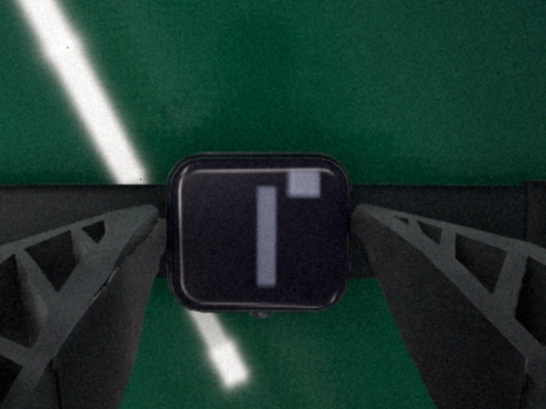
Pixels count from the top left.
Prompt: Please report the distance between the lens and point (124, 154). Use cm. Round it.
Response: 13 cm

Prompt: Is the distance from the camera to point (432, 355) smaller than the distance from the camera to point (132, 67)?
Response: yep

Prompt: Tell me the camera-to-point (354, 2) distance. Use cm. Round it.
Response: 12 cm

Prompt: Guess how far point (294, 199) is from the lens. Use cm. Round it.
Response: 12 cm

